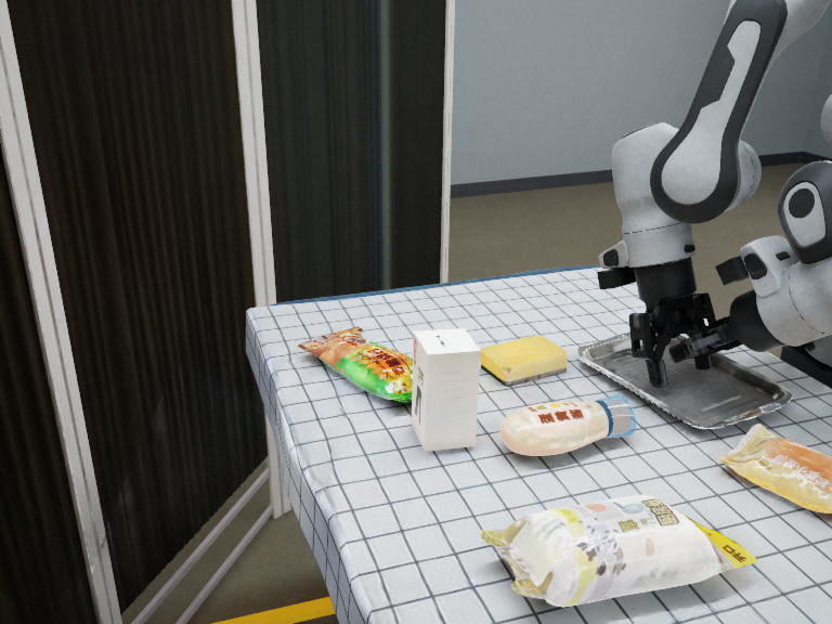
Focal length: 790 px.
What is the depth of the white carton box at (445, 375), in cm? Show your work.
Actual size: about 14.2 cm
Endpoints: (444, 449), (446, 329)
Size in the image = sqrt((446 - 444)^2 + (449 - 329)^2) = 120 px
Depth = focal length * actual size / size in the image = 790 * 14.2 / 120 = 93.5 cm
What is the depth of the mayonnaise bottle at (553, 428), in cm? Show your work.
Actual size: about 13.0 cm
Endpoints: (500, 434), (608, 422)
Size in the image = sqrt((608 - 500)^2 + (434 - 422)^2) = 109 px
Depth = focal length * actual size / size in the image = 790 * 13.0 / 109 = 94.2 cm
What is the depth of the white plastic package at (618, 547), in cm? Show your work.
Actual size: about 9.0 cm
Endpoints: (609, 499), (627, 594)
Size in the image = sqrt((627 - 609)^2 + (594 - 499)^2) = 97 px
Depth = focal length * actual size / size in the image = 790 * 9.0 / 97 = 73.3 cm
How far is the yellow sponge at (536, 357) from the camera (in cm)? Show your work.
Actual size: about 11.9 cm
Endpoints: (483, 370), (565, 350)
Size in the image = sqrt((565 - 483)^2 + (370 - 350)^2) = 84 px
Depth = focal length * actual size / size in the image = 790 * 11.9 / 84 = 111.9 cm
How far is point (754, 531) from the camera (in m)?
0.80
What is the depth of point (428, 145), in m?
1.89
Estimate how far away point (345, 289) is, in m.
1.87
